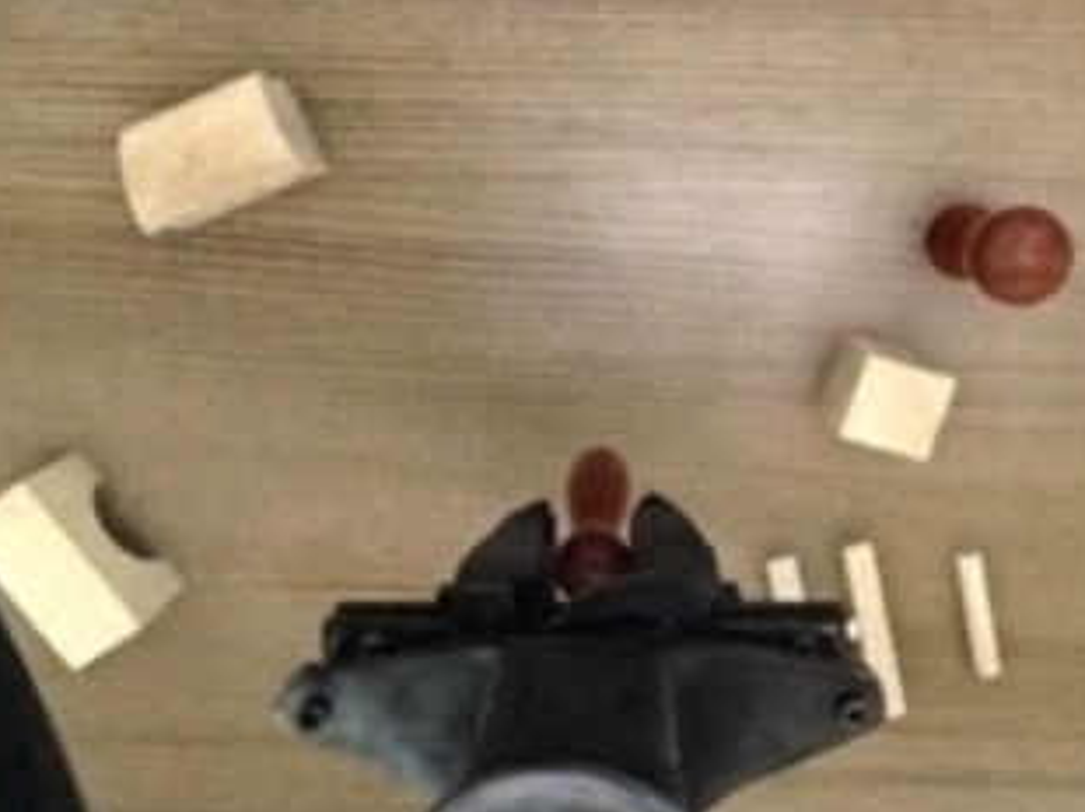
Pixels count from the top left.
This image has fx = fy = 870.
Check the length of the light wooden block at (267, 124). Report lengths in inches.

Approx. 2 in.

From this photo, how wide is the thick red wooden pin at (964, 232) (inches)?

Approx. 1 in.

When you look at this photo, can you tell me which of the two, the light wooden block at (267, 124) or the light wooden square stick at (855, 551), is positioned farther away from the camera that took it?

The light wooden square stick.

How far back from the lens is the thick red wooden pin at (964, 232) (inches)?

Approx. 10 in.

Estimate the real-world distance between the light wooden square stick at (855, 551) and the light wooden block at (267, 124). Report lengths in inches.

Approx. 9 in.

